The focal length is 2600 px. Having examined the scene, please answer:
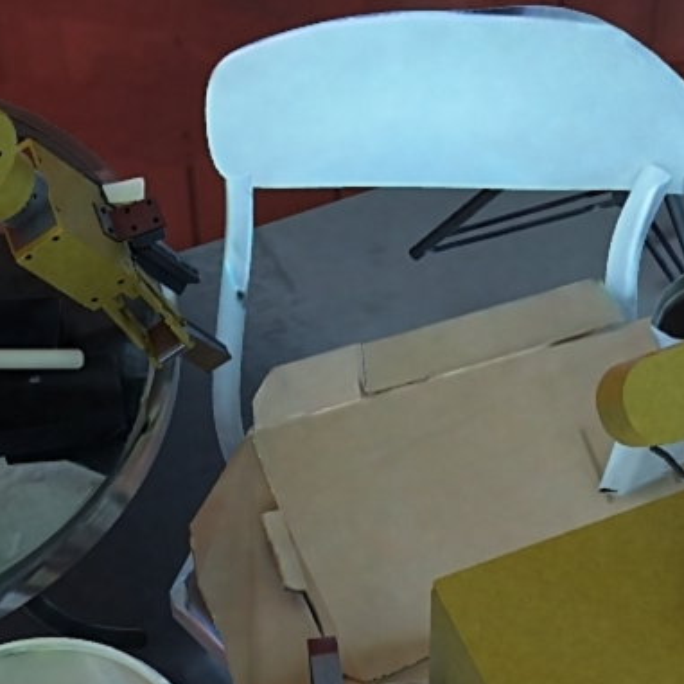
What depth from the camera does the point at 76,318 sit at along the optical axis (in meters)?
2.05

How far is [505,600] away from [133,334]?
521mm

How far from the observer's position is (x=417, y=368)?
2.22m

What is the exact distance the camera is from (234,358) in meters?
2.27

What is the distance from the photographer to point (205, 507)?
85.33 inches

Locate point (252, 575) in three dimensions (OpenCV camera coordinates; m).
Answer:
(-0.073, 0.191, 2.123)

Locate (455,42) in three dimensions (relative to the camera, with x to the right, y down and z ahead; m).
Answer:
(0.096, -0.254, 2.208)

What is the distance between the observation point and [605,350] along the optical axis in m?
2.23

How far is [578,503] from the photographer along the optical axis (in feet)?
6.98

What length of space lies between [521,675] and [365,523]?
0.81 metres

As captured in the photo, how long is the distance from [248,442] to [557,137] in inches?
14.75

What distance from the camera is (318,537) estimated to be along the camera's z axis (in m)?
2.12

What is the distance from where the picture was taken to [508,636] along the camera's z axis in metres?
1.34

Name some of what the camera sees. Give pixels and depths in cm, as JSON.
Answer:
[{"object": "white chair", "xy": [329, 87], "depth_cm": 221.0}]

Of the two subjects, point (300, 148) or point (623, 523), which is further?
point (300, 148)

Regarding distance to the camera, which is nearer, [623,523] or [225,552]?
[623,523]

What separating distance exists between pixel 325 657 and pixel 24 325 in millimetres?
726
